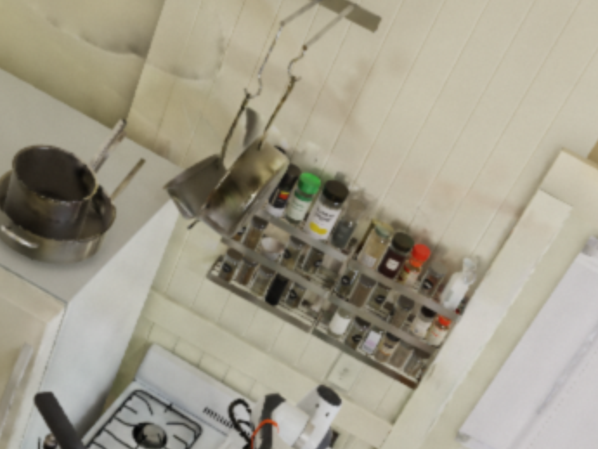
Relative to the camera, the small pan at (61,177) sits at a depth of 8.4 feet.
Relative to the camera, the point at (200,18) sits at a depth of 9.1 feet.
Relative to the camera, the hanging saucepan at (193,191) sits at a depth of 8.6 feet.
Relative to the camera, the lemon pepper jar at (331,201) sits at a depth of 9.2 feet.
Relative to the camera, the point at (583,432) sits at a depth of 10.1 feet.
Relative to the camera, the hanging metal pan at (226,215) sits at a depth of 8.4 feet.
The camera is separated from the point at (4,101) by 9.4 feet.
